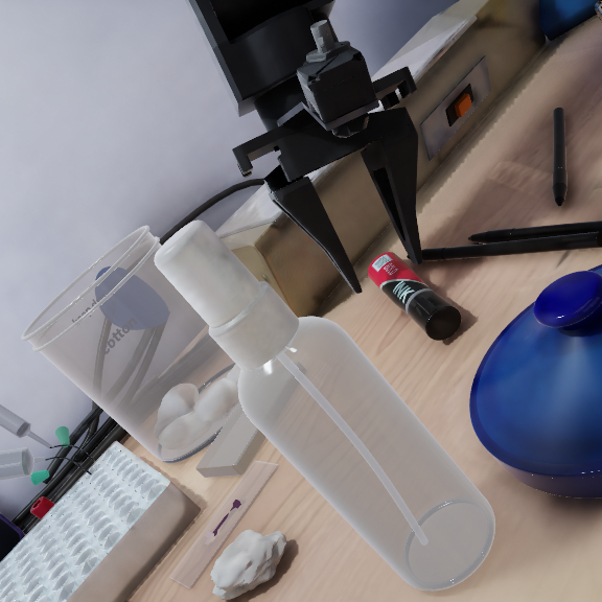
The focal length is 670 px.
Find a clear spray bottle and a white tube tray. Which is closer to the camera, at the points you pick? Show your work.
Clear spray bottle: pixel (299, 404), depth ≈ 19.5 cm
White tube tray: pixel (108, 533), depth ≈ 39.0 cm
Compare the depths: 19.5 < 39.0
Closer: clear spray bottle
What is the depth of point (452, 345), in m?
0.34
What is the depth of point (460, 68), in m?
0.56
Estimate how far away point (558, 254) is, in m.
0.34
